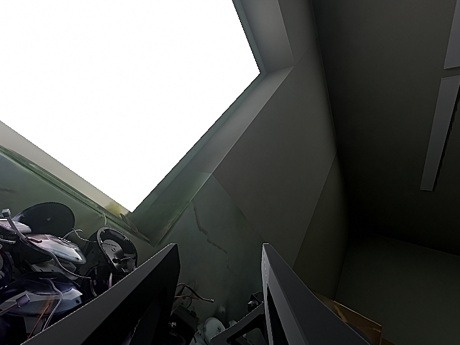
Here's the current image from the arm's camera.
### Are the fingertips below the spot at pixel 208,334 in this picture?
No.

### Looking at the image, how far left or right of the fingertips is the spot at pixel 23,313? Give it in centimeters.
24.0 cm to the left.

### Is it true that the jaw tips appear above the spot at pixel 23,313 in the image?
Yes.

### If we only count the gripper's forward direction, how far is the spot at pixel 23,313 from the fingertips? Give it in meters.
About 0.081 m.

